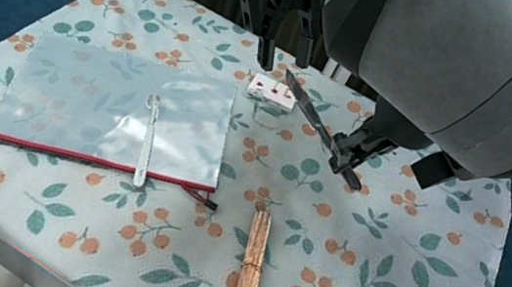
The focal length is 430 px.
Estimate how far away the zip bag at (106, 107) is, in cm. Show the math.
True size ≈ 33.7 cm
Edge pixels: (13, 77), (224, 146)
Size in the image = √((224 - 13)² + (146 - 77)²) = 222 px
Depth = focal length · true size / size in the image = 430 · 33.7 / 222 = 65.3 cm
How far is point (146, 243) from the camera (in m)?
0.550
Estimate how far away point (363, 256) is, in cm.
60.8
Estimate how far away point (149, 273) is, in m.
0.529
